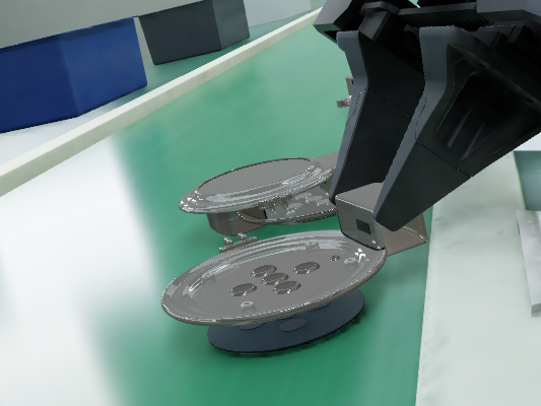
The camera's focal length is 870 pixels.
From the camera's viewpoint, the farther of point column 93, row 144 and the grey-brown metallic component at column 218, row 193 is point column 93, row 144.
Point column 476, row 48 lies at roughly 29.7 cm from the camera.
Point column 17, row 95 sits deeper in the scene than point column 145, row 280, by 81.4 cm.
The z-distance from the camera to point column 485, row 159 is 32.9 cm.
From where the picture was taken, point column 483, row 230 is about 34.1 cm away.
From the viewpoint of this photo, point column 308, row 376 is 29.6 cm away.
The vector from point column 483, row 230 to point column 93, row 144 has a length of 74.9 cm.
